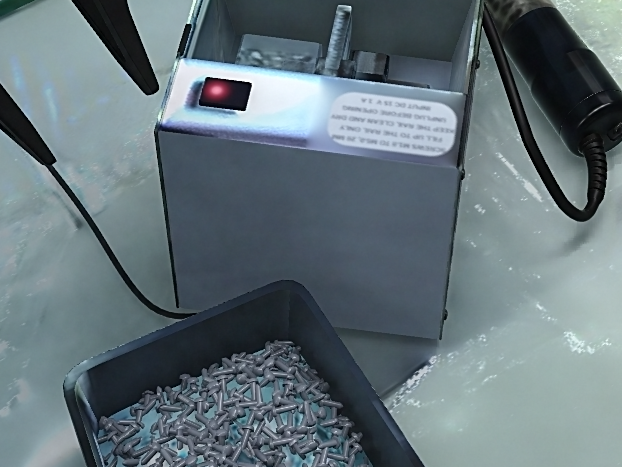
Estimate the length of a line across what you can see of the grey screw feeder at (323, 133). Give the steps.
Actual size ≈ 12.6 cm
Edge pixels: (159, 112), (465, 151)
Size in the image = sqrt((465 - 159)^2 + (151 - 112)^2) = 308 px
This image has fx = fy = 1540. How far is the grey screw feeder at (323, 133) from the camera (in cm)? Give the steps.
Distance = focal length * actual size / size in the image = 1540 * 12.6 / 308 = 63.0 cm
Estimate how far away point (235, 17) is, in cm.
71.4
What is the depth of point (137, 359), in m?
0.652
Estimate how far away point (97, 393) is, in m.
0.651
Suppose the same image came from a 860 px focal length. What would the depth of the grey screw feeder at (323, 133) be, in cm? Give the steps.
Distance = focal length * actual size / size in the image = 860 * 12.6 / 308 = 35.2 cm
